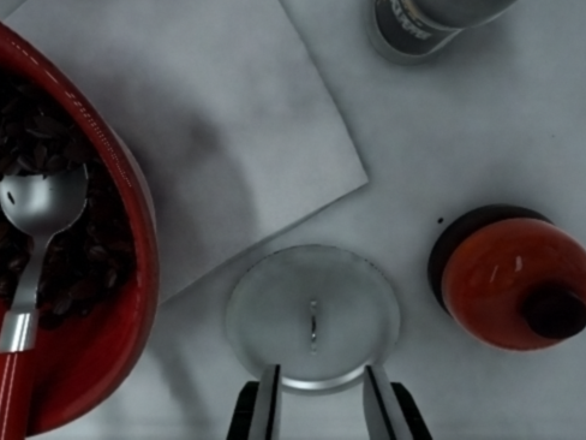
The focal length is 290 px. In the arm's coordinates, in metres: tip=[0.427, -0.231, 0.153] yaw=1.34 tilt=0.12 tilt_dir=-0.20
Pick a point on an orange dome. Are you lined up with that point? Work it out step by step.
Orange dome: at (495, 301)
Going straight down, the gripper lands at: (316, 305)
Gap right in the picture ≈ 0.075 m
Gap up in the picture ≈ 0.025 m
Picture right, in the arm's axes = (cos(yaw), sin(yaw)) = (cos(1.34), sin(1.34)) = (0.229, 0.973)
Picture up, in the arm's axes = (-sin(yaw), cos(yaw)) = (-0.973, 0.229)
Move = gap right × picture right + gap up × picture up = 0.075 × (0.229, 0.973) + 0.025 × (-0.973, 0.229) = (-0.007, 0.079) m
Target = tip + move = (0.427, -0.231) + (-0.007, 0.079) = (0.420, -0.152) m
Length of the move = √((-0.007)² + 0.079²) = 0.079 m
Lined up (within 0.02 m)? 0.079 ≥ 0.02, so no
